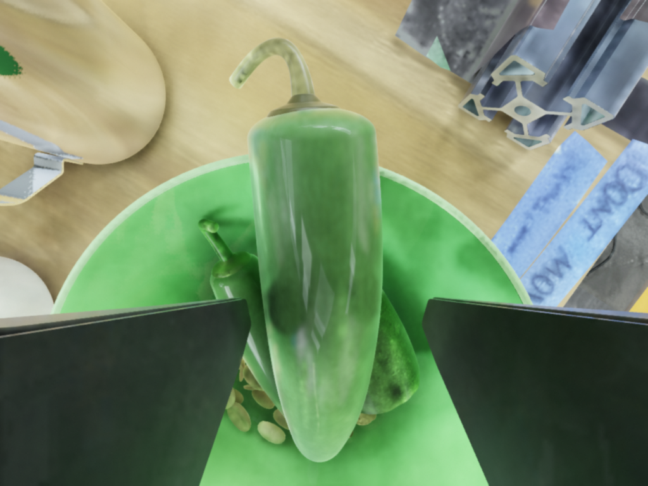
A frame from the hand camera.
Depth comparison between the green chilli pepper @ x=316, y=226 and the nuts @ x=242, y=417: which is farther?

the nuts

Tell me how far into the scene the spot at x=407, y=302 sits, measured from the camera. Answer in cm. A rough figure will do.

13 cm

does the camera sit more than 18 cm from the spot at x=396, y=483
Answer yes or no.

no

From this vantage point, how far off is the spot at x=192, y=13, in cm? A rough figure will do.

14 cm

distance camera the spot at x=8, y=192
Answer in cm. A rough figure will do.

12 cm

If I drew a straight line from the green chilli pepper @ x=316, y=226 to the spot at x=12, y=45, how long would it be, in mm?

106 mm

